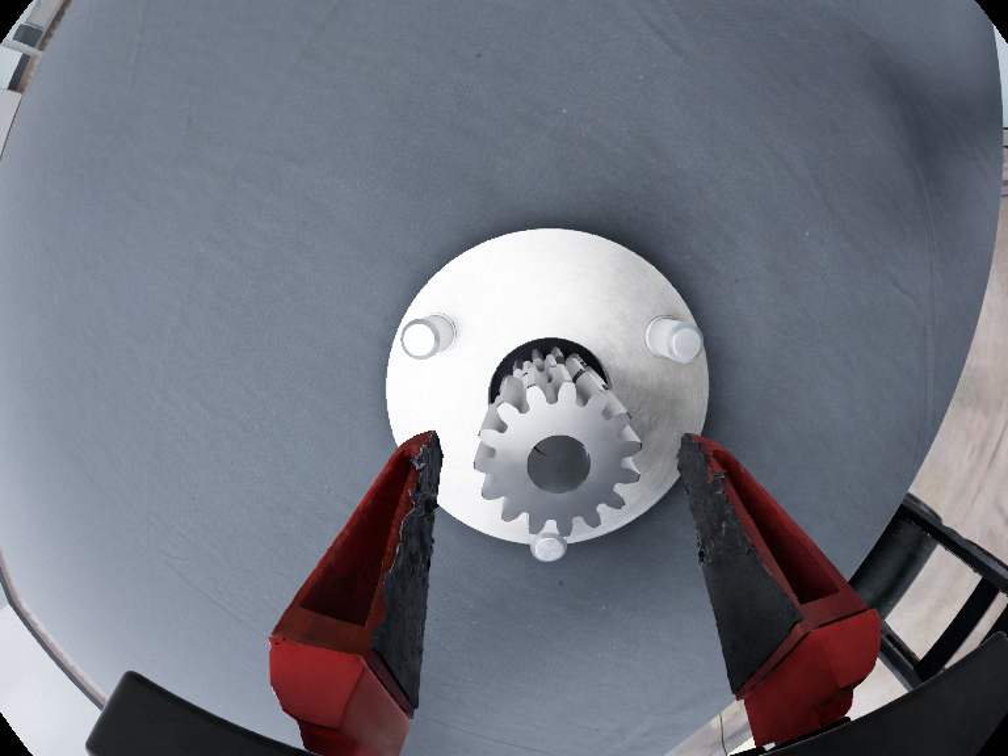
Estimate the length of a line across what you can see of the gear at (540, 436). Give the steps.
Actual size ≈ 3.9 cm
Endpoints: (501, 391), (598, 505)
Size in the image = √((598 − 501)² + (505 − 391)²) = 150 px
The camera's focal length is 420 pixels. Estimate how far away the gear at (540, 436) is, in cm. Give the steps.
Depth = focal length × actual size / size in the image = 420 × 3.9 / 150 = 10.9 cm
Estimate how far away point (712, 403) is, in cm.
17.2
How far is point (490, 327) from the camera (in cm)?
16.3
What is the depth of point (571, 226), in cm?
16.2
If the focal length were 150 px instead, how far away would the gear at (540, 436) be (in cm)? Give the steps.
Depth = focal length × actual size / size in the image = 150 × 3.9 / 150 = 3.9 cm
